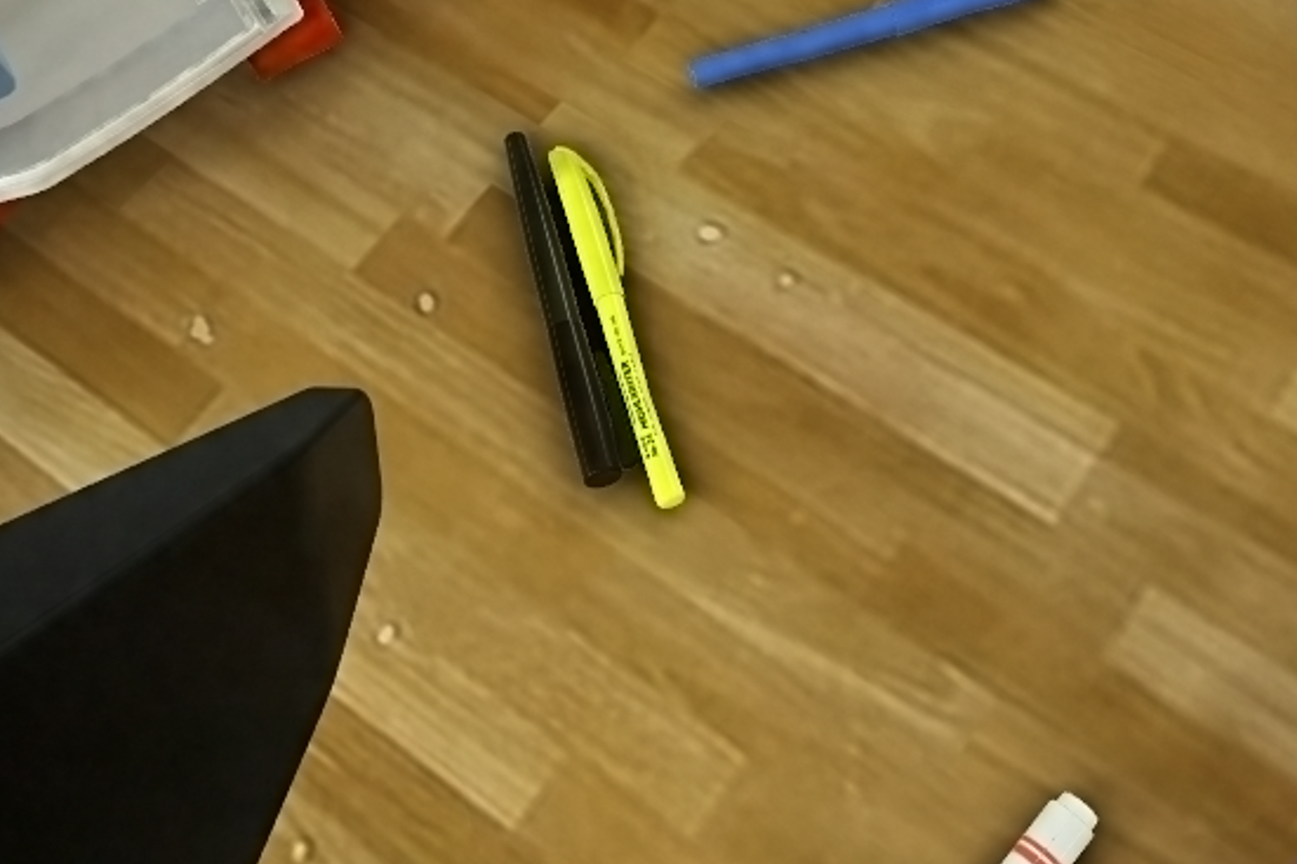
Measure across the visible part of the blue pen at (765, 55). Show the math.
True size ≈ 7.5 cm
Endpoints: (692, 77), (894, 18)
Apparent size = √((894 − 692)² + (77 − 18)²) = 210 px
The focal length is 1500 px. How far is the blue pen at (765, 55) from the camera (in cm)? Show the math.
Depth = focal length × true size ÷ apparent size = 1500 × 7.5 ÷ 210 = 53.6 cm
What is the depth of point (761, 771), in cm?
42.7
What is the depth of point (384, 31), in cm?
55.5
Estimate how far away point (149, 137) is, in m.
0.537
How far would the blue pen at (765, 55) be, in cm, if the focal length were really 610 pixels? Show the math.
Depth = focal length × true size ÷ apparent size = 610 × 7.5 ÷ 210 = 21.8 cm
